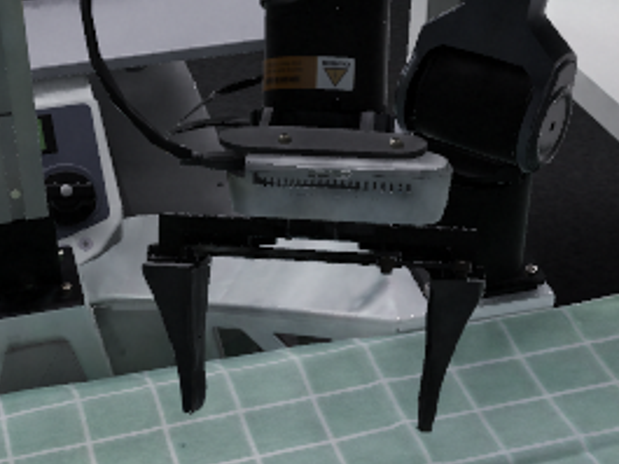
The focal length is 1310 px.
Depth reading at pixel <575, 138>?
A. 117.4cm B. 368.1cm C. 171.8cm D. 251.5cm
D
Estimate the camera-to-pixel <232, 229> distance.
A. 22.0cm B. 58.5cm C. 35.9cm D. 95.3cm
B
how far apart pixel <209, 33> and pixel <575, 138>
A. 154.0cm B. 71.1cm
A
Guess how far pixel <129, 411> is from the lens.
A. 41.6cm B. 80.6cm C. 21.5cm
B
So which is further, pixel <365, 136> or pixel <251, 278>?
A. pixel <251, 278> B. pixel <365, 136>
A
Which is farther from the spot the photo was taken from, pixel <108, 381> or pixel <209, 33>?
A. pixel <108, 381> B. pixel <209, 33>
B
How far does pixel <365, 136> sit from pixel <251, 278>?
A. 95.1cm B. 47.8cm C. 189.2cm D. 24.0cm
B
